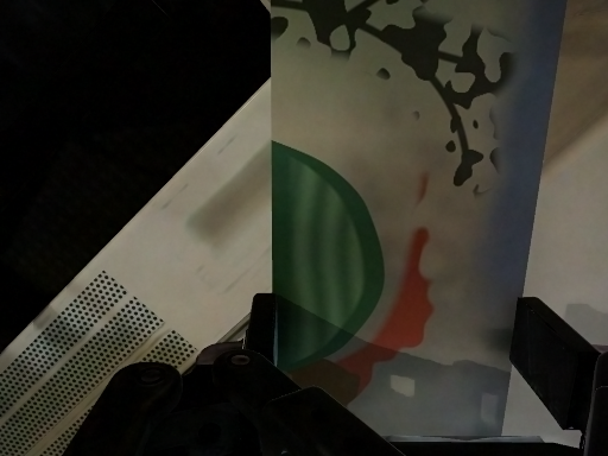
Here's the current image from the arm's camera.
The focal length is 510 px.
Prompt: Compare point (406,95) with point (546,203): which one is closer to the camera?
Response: point (406,95)

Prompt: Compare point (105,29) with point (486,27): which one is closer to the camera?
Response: point (486,27)

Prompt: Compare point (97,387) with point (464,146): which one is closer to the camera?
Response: point (464,146)

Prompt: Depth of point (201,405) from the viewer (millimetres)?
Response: approximately 107 millimeters

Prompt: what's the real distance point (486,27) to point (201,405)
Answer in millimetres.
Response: approximately 116 millimeters

